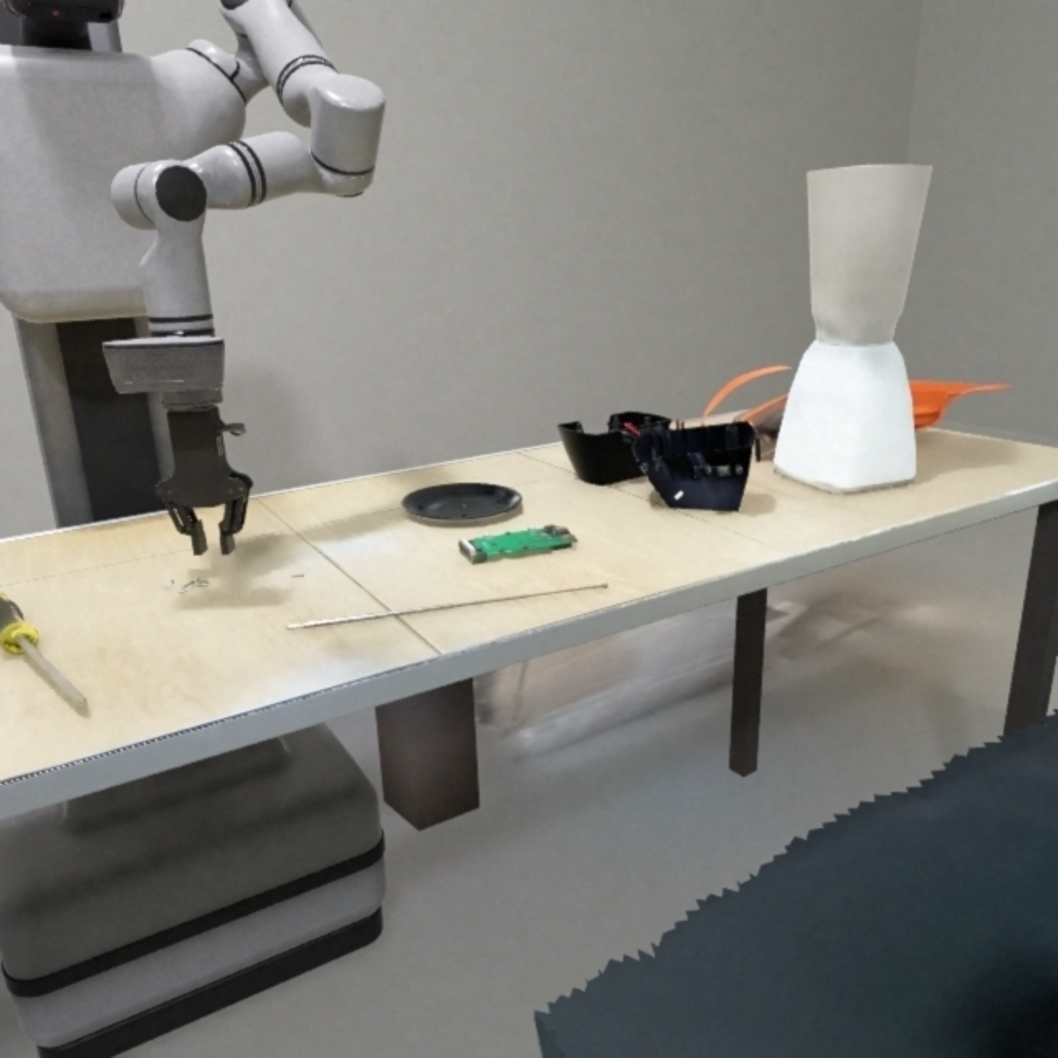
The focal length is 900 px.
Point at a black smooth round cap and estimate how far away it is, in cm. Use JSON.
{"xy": [490, 498], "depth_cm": 114.6}
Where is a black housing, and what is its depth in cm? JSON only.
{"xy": [700, 460], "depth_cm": 104.3}
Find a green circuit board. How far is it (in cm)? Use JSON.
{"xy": [526, 538], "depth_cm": 97.6}
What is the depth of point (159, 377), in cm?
75.5
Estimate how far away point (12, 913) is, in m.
1.083
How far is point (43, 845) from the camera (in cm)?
118.0
